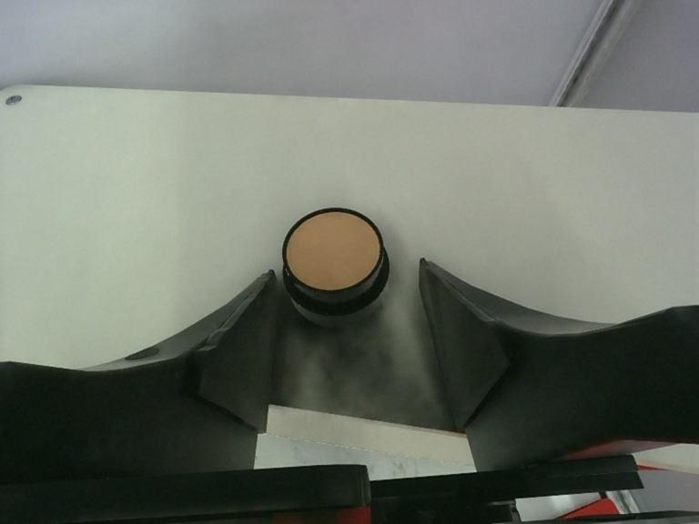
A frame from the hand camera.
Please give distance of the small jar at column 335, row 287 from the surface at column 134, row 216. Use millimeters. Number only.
133

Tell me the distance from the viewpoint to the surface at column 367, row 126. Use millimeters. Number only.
213

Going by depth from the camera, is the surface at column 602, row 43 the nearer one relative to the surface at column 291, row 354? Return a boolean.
false

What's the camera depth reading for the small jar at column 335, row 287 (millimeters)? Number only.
125

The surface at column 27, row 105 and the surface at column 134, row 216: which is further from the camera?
surface at column 27, row 105

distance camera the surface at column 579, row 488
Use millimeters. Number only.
68

